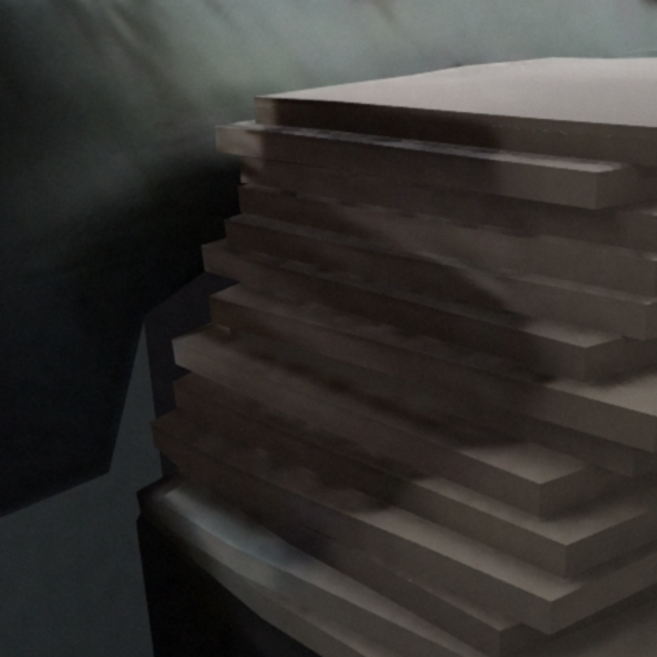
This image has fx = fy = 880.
1. Is pixel <571, 365> nearer the camera than pixel <373, 118> is?
Yes
2. Can you measure pixel <571, 365> to pixel <637, 579> in cm? Use a full sentence.
From pixel <571, 365> to pixel <637, 579> it is 4.4 cm.
3. i need the depth for pixel <482, 521>
(in cm) Use a full sentence.
In camera coordinates, pixel <482, 521> has a depth of 18.0 cm.
